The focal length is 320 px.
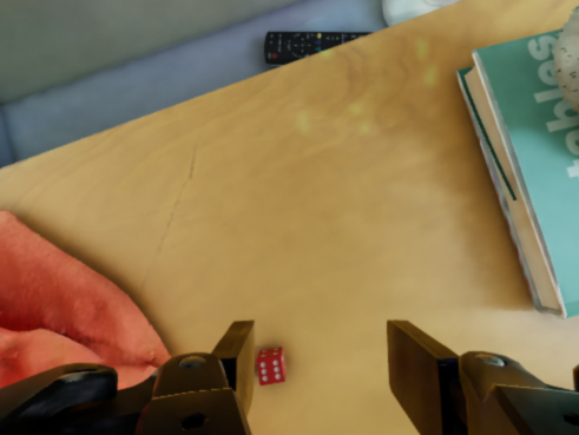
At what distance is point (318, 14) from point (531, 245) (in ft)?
1.40

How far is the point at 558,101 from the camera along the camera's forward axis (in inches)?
7.00

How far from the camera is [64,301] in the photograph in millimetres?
194

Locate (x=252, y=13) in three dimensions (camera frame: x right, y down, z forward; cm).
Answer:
(-5.5, -30.4, 45.0)

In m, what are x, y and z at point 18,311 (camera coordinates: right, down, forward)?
(-0.166, 0.056, 0.201)

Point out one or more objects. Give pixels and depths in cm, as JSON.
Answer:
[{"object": "red die", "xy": [269, 362], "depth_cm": 18.9}]

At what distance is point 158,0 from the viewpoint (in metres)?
0.38

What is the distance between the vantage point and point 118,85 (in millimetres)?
459

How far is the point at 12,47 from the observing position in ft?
1.22

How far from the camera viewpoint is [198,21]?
1.411 ft

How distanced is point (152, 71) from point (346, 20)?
0.29 metres

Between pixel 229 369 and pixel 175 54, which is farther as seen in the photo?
pixel 175 54

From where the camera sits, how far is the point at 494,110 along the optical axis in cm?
18.2

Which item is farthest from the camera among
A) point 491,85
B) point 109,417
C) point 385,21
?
point 385,21

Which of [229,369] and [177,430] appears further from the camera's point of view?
[229,369]

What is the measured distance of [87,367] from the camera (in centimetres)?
6.3

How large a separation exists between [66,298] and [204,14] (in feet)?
1.31

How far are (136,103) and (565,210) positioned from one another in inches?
19.54
